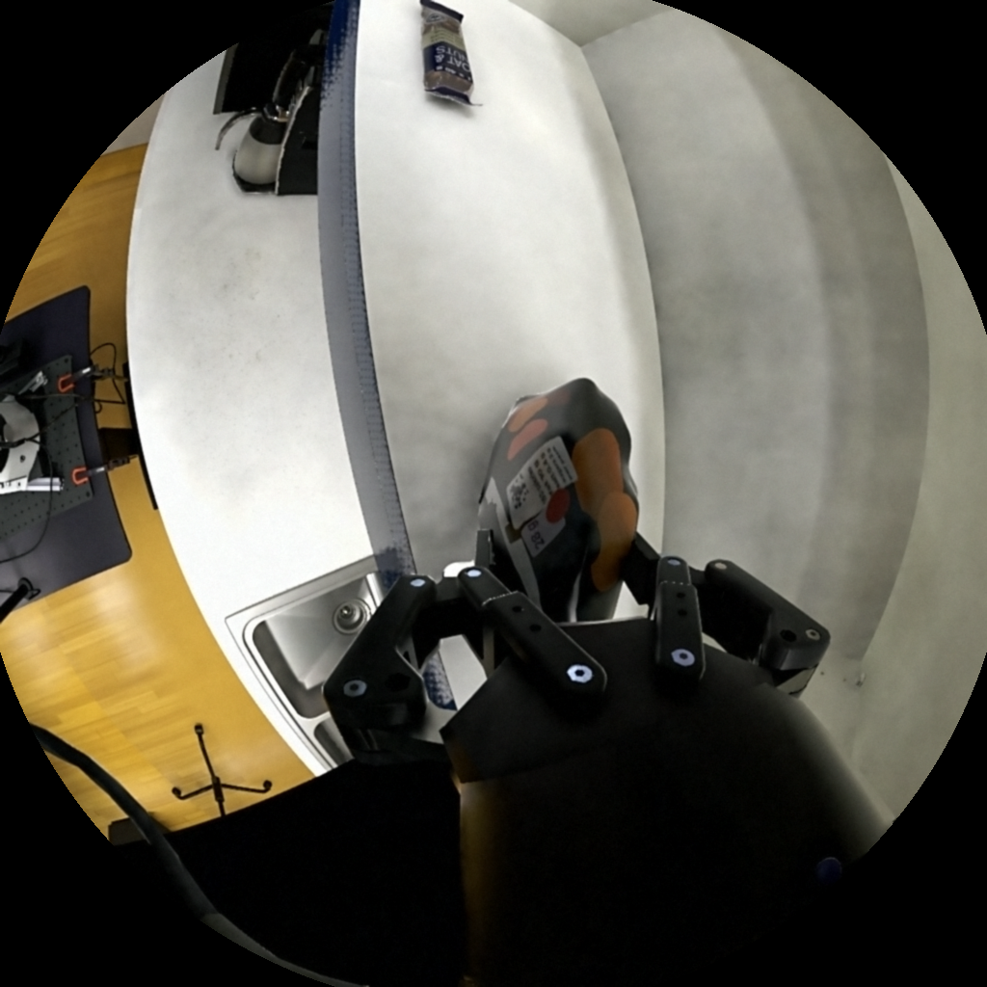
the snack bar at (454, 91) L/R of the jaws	Left
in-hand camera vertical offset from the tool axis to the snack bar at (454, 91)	29.2 centimetres up
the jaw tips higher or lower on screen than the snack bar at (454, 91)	Lower
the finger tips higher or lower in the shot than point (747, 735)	Higher
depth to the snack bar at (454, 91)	12.7 centimetres
